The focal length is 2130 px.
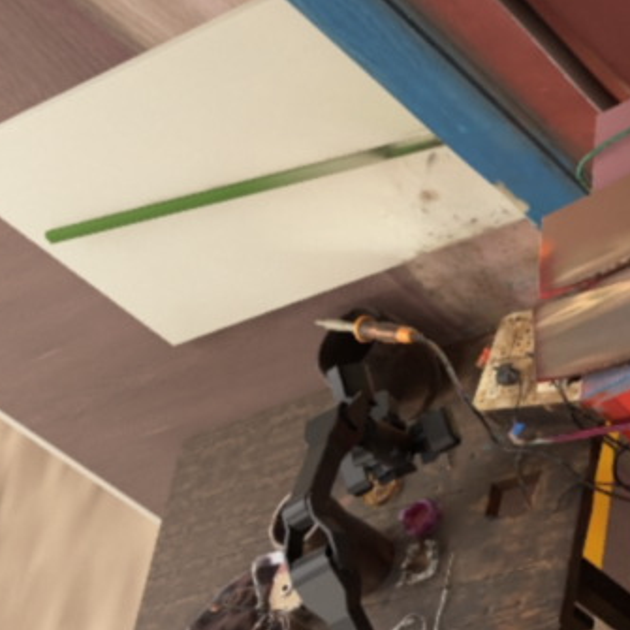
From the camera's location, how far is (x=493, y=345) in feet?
10.37

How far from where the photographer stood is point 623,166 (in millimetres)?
2494

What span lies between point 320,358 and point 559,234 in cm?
85.7

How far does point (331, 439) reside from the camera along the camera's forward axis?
9.404 feet

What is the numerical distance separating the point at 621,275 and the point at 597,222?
0.310 ft

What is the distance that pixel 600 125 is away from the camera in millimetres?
2570

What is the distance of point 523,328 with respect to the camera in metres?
3.13

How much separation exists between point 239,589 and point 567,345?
102.6 centimetres

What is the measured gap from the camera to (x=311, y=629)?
10.333ft

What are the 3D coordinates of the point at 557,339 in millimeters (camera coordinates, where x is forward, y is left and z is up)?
(2388, -272, -27)

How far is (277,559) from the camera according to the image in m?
3.31

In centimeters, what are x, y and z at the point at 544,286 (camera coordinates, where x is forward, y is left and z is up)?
(246.0, -26.5, 3.2)

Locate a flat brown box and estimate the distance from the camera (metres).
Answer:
(623, 213), 2.431 metres

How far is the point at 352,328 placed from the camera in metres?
3.23
